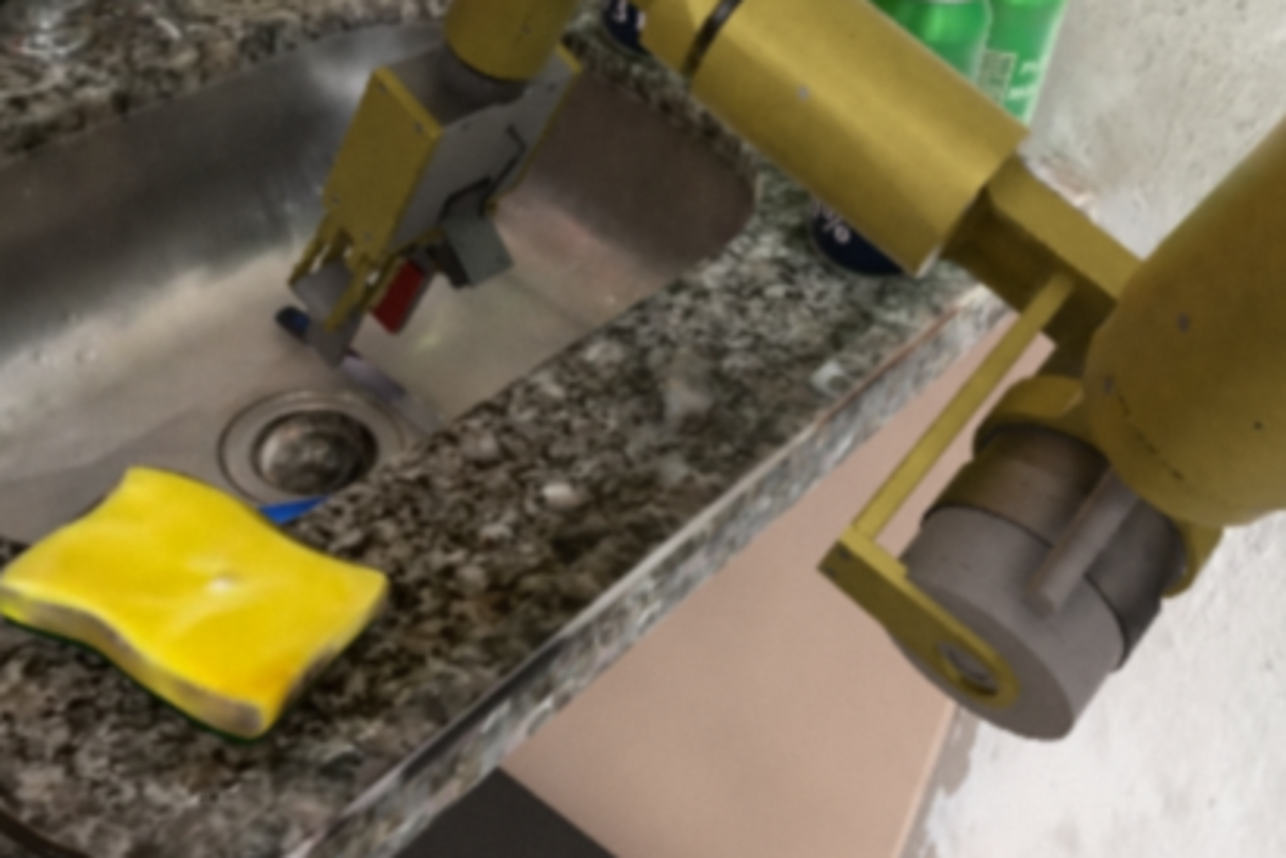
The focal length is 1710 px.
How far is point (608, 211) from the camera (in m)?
0.993
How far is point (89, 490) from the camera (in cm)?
81.9
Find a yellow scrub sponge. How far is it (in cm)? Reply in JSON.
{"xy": [204, 637], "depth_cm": 56.5}
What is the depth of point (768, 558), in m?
1.164
